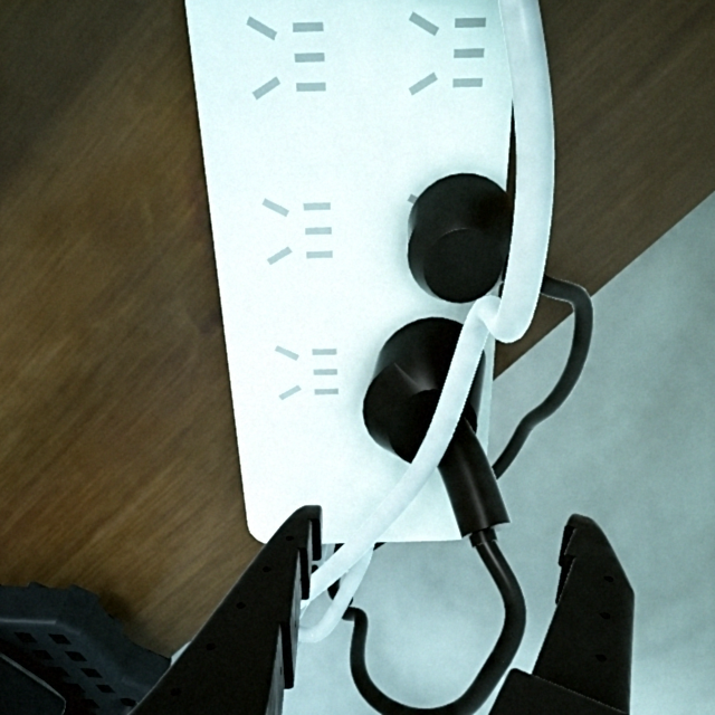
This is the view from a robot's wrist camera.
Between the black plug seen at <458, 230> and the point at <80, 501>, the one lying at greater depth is the point at <80, 501>.
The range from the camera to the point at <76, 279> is 0.212 meters.
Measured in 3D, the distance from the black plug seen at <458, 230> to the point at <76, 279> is 0.120 meters.
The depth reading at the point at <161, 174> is 0.198 meters.
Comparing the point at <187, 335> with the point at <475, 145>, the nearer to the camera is the point at <475, 145>.
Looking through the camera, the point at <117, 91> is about 0.188 meters away.
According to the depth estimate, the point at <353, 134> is 0.167 meters from the camera.
